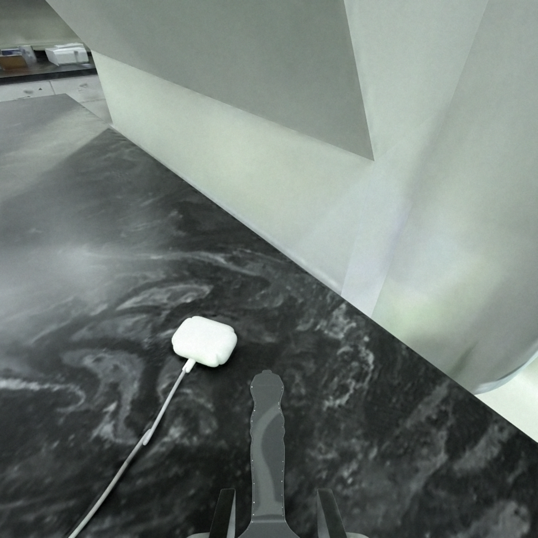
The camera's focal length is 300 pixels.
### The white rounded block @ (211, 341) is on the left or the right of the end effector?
Left.

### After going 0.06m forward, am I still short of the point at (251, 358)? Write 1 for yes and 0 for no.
1

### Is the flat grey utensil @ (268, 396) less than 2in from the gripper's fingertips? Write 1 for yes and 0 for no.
0

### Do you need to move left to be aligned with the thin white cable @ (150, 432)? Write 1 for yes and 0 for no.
1

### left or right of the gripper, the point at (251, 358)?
Left.

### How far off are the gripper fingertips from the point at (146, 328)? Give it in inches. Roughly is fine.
9in.

